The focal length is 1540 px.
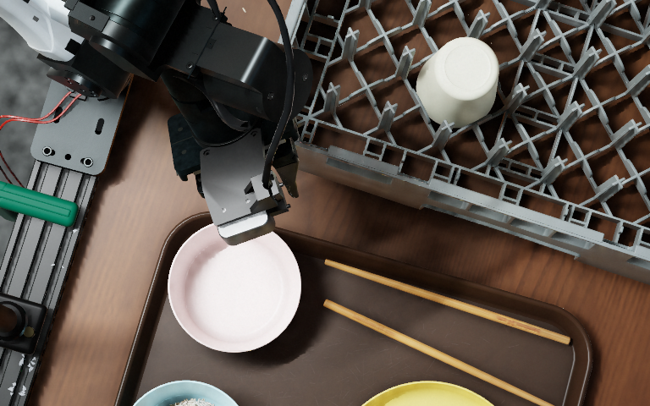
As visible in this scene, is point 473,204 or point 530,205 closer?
point 473,204

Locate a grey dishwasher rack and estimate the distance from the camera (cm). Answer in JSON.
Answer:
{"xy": [360, 178], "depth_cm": 139.6}

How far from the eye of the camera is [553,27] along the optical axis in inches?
57.39

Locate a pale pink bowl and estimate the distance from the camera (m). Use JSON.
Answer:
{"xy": [205, 287], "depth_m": 1.420}

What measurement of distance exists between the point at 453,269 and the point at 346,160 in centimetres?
16.9

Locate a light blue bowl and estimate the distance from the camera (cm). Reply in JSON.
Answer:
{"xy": [217, 397], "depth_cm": 138.3}

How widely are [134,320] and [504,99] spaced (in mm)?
403

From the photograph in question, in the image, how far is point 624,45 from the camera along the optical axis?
1477 millimetres

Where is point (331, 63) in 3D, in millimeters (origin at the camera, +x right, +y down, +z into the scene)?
(6, -131, 1444)

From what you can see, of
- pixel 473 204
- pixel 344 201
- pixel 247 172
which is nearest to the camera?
pixel 247 172

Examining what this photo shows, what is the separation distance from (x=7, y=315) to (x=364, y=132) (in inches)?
14.76

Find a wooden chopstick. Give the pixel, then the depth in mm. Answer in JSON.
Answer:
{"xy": [461, 304], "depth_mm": 1422}

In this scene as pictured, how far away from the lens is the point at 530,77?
57.82 inches

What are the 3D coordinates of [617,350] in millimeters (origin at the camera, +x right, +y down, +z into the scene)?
(272, 138, 1433)

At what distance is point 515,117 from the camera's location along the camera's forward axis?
144.4 centimetres

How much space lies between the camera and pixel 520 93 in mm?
1378

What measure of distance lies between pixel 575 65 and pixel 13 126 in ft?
3.351

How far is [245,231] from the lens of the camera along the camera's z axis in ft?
3.872

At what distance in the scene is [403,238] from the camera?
144.1 centimetres

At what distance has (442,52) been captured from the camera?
1363 millimetres

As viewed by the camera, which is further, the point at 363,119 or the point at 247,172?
the point at 363,119
